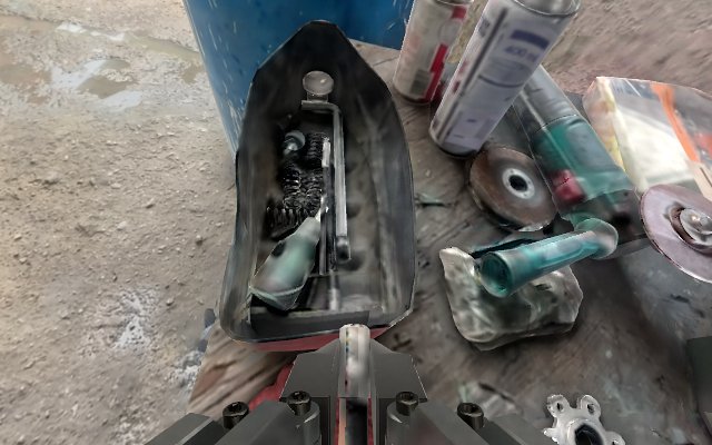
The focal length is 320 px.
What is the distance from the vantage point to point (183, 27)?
159.4 cm

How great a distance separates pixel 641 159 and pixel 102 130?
1.569 m

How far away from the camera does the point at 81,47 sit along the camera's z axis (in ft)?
4.636

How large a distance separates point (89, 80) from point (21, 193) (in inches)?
21.92

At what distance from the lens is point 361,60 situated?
0.986 feet

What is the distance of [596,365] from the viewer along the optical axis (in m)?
0.289

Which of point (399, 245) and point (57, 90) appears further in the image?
point (57, 90)

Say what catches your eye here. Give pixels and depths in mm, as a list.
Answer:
- white spray can (416, 83): 378 mm
- dark coil spring (297, 193): 299 mm
- abrasive disc (514, 177): 362 mm
- angle grinder (625, 217): 285 mm

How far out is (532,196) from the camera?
354mm

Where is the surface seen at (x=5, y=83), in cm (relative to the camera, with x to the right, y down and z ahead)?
(-136.9, -54.0, 125.0)

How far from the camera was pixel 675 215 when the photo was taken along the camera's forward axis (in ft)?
0.867

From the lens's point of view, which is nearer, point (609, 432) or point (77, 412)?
point (609, 432)

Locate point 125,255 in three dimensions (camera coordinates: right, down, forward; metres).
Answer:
(-0.739, 0.105, 1.027)

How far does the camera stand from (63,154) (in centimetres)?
114.7

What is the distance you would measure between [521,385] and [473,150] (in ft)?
0.791

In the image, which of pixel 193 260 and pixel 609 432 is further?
pixel 193 260

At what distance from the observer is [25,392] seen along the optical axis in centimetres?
82.4

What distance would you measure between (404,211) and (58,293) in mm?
1170
